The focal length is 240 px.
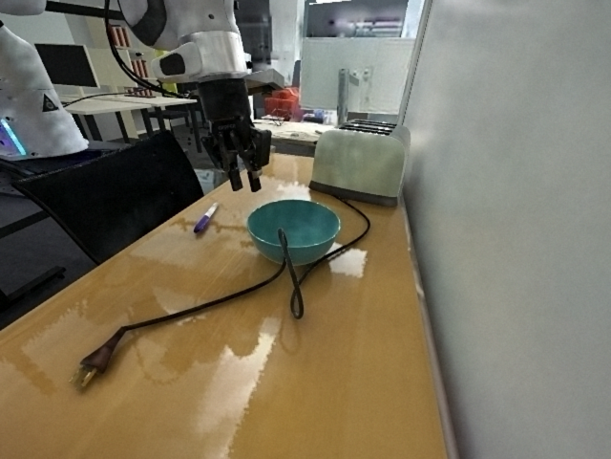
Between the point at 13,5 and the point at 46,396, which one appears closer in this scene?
the point at 46,396

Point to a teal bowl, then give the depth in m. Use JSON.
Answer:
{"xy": [302, 219], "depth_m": 0.524}

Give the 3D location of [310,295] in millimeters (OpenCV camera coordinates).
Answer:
(8, 104, 383)

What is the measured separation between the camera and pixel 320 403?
256 millimetres

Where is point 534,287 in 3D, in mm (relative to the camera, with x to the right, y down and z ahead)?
(201, 51, 212)

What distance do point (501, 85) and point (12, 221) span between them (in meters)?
0.818

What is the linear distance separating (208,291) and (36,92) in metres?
0.628

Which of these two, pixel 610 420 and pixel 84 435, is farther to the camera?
pixel 84 435

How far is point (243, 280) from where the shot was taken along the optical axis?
0.402 m

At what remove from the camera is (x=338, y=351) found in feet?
1.003

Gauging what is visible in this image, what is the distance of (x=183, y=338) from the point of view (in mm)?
311

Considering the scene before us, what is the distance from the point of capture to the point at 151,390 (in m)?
0.258

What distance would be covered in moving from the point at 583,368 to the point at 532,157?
190 millimetres

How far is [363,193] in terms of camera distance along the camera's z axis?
668 millimetres

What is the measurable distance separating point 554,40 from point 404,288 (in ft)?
1.119

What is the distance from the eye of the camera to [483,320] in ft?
0.907

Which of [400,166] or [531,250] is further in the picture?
[400,166]

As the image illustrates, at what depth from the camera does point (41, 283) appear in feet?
4.401
